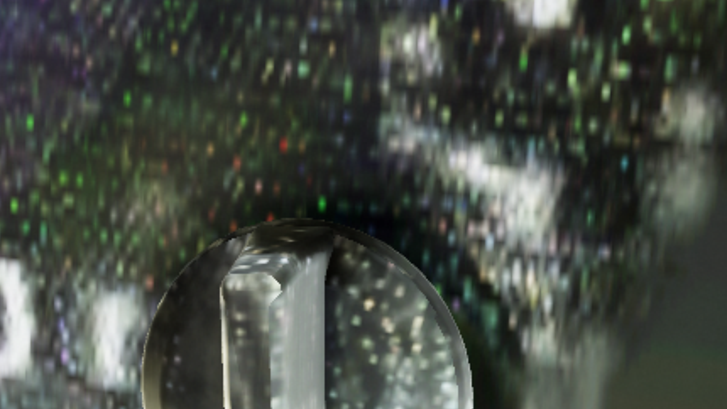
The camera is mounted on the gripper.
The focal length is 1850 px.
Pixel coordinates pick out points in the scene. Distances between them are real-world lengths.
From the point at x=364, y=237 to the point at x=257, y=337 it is 2.5 cm.
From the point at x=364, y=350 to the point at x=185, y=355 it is 2.3 cm.
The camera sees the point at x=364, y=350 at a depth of 23.1 cm.
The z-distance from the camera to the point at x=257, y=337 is 21.6 cm.
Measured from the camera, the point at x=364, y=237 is 23.5 cm away.
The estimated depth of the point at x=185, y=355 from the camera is 23.6 cm.
